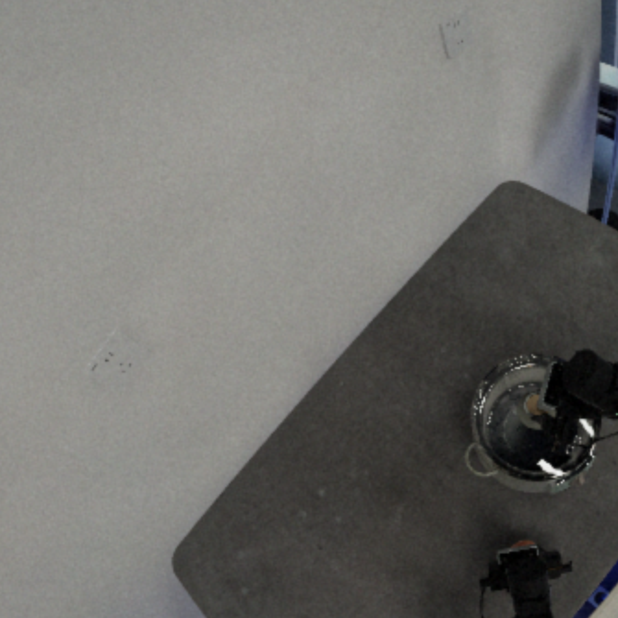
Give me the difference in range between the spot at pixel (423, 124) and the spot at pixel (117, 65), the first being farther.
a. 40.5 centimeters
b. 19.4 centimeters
a
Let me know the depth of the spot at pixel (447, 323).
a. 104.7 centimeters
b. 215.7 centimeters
a
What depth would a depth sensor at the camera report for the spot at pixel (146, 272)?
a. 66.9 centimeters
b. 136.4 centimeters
a
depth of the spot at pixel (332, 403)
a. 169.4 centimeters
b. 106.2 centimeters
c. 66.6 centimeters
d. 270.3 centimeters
b
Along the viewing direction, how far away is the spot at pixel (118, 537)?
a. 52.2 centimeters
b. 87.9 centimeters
b
